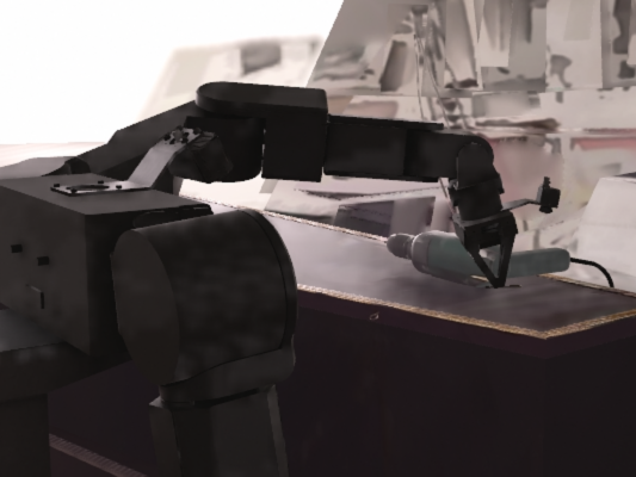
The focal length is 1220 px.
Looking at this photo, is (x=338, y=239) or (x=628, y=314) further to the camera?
(x=338, y=239)

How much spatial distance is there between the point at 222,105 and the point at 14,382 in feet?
1.935

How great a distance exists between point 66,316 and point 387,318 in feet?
2.281

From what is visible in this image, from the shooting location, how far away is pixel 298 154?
1.536 meters

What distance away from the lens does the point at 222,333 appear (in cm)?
89.8

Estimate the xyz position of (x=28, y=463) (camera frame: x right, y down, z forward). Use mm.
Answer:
(-246, 191, 1036)

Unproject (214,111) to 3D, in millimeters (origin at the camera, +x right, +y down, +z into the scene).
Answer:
(-129, -157, 1514)

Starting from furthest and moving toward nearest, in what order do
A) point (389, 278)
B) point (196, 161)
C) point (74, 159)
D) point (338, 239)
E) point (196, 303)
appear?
point (338, 239) → point (389, 278) → point (74, 159) → point (196, 161) → point (196, 303)

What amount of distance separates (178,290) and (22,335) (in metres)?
0.240

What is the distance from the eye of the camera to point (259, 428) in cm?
93.1

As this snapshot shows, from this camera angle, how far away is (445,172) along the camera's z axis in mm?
1564

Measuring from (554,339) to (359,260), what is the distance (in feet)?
1.778

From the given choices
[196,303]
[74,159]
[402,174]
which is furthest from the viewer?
[402,174]

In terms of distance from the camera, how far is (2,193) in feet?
3.741

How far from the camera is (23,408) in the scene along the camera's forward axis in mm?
1026

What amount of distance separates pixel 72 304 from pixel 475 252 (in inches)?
27.99

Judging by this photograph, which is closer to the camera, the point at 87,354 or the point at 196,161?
the point at 87,354

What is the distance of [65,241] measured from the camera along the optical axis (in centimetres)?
101.3

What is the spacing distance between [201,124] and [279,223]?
33.20 inches

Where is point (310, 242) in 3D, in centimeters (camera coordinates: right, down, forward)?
(-1.3, 0.7, 213.7)

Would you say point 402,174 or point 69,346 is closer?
point 69,346

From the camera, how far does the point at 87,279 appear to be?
0.978 m

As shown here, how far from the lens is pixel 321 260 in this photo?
77.80 inches
